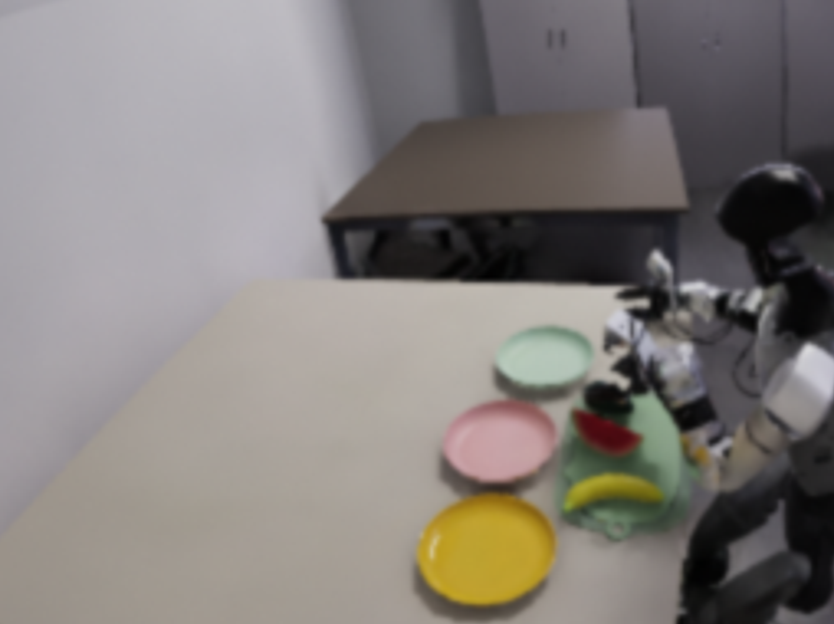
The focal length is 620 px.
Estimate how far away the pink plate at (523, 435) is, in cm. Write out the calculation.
Real size ≈ 19.6 cm
Edge pixels: (443, 441), (558, 441)
Apparent size = 558 - 443 = 115 px
Distance from the camera = focal length × real size / apparent size = 620 × 19.6 / 115 = 105.7 cm
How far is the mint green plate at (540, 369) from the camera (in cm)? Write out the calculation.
Real size ≈ 19.4 cm
Edge pixels: (495, 357), (593, 357)
Apparent size = 593 - 495 = 98 px
Distance from the camera = focal length × real size / apparent size = 620 × 19.4 / 98 = 122.7 cm
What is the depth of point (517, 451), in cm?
100.6
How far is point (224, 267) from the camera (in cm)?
169.0
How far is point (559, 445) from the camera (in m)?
1.005
